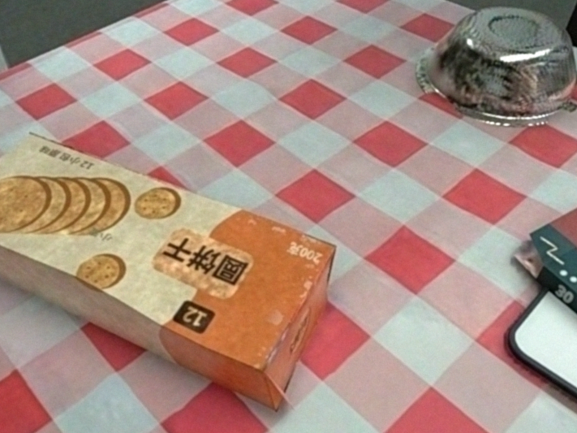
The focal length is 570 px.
How far from the camera would you say pixel (381,114) is?
Answer:
0.482 meters
Pixel (58,100) is how far from the camera?
Answer:
0.487 meters
Need the closer of pixel (462,34) and pixel (81,195) to the camera.
Answer:
Pixel (81,195)
Give me the depth of pixel (201,282).
Answer:
0.296 meters
depth of pixel (346,164)
Answer:
0.439 meters
depth of pixel (437,363)
Answer:
0.330 meters
